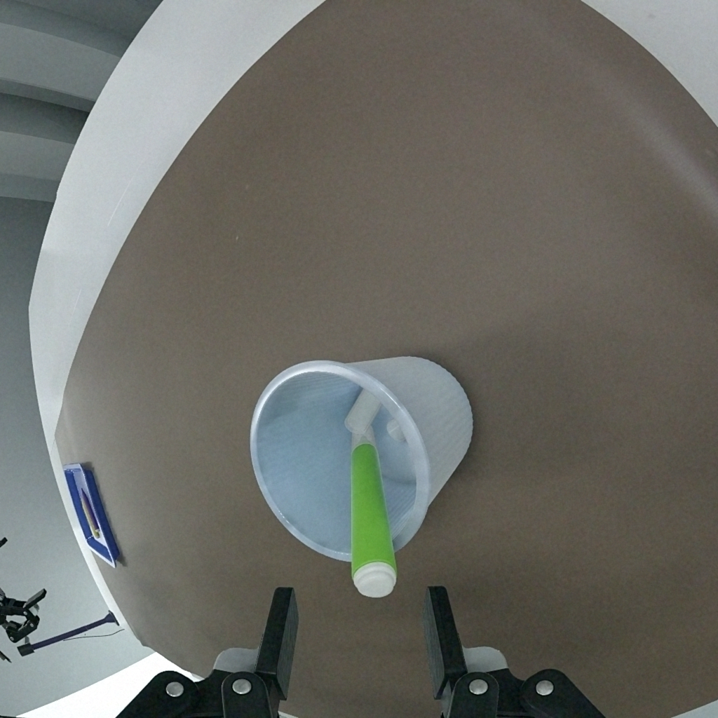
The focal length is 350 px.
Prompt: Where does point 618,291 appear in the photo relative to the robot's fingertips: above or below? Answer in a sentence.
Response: Point 618,291 appears above the robot's fingertips in the photo.

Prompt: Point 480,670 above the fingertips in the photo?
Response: No.

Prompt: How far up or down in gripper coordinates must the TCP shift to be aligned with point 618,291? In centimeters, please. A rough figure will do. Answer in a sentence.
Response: The gripper should go 11 cm up.

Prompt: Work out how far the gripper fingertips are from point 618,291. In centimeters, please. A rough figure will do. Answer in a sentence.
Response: I estimate 19 cm.

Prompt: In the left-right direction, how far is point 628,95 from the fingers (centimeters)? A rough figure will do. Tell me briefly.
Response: Maybe 17 cm right.

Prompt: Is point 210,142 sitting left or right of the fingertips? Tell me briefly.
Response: Should be left.

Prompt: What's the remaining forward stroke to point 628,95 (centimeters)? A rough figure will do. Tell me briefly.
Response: 7 cm along the approach axis.

